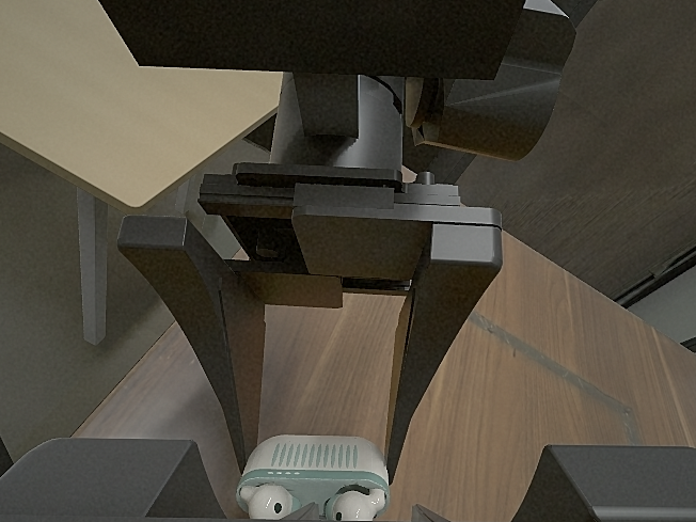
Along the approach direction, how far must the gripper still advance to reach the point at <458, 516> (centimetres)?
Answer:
The point at <458, 516>: 11.6 centimetres.
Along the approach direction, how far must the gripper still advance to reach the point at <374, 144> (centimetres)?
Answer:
The point at <374, 144>: 5.6 centimetres.
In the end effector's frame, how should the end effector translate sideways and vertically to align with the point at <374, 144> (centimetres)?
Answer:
It's 0.2 centimetres right and 12.3 centimetres up.
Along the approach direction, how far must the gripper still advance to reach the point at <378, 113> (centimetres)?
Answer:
The point at <378, 113>: 6.6 centimetres.
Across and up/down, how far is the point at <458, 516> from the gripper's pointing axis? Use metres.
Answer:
Go 0.070 metres right and 0.140 metres down.
